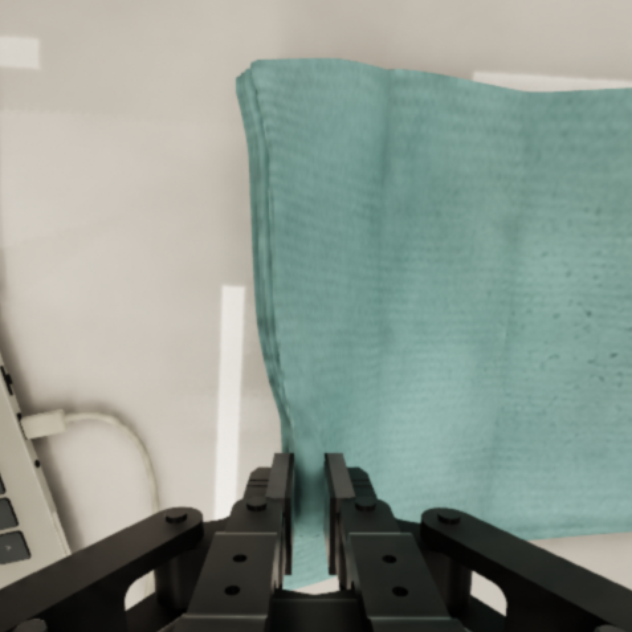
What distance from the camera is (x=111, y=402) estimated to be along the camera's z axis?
0.777 feet

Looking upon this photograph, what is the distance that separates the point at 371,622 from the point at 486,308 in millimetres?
184

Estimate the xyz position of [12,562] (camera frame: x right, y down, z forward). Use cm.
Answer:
(-15.8, 12.8, 22.2)

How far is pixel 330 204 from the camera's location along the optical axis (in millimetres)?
181

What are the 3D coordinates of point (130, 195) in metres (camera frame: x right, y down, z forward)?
(-0.090, -0.056, 0.234)

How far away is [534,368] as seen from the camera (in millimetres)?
231

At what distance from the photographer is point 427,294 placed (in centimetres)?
21.6

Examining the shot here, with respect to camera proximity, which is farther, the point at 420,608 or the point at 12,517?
the point at 12,517

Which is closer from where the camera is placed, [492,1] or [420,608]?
[420,608]

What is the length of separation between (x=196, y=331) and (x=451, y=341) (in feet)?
0.40

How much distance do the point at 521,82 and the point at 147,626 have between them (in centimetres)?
26.1

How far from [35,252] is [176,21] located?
0.407ft

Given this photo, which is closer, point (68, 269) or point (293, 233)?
point (293, 233)

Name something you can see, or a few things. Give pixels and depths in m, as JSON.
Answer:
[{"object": "white charging cable", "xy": [121, 424], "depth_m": 0.232}]

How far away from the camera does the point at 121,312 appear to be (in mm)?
235

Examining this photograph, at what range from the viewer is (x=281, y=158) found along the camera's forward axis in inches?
6.26

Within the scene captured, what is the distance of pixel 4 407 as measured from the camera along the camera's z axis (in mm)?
219

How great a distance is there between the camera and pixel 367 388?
19.7 centimetres
